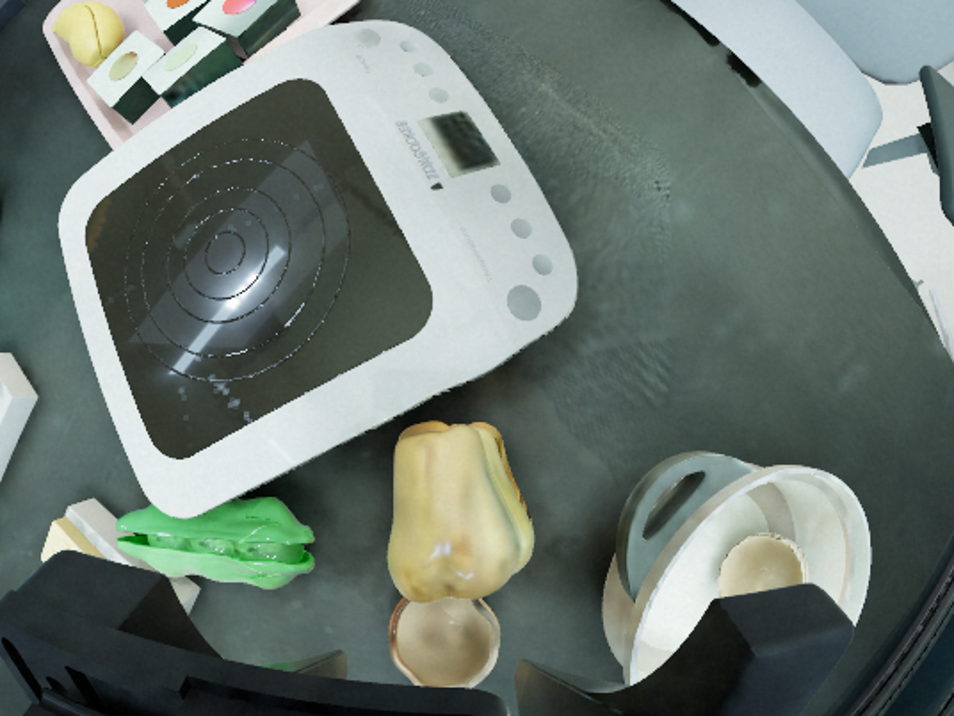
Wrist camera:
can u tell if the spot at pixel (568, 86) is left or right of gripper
Right.
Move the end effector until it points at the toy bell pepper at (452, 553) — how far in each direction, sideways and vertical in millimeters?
Right by 6 millimeters; up by 45 millimeters.
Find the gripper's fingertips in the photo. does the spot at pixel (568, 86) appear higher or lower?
Higher.
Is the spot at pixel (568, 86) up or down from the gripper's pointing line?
Up.
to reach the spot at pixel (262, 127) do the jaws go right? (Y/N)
N.
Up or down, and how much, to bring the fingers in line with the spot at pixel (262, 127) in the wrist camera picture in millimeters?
Up by 178 millimeters.
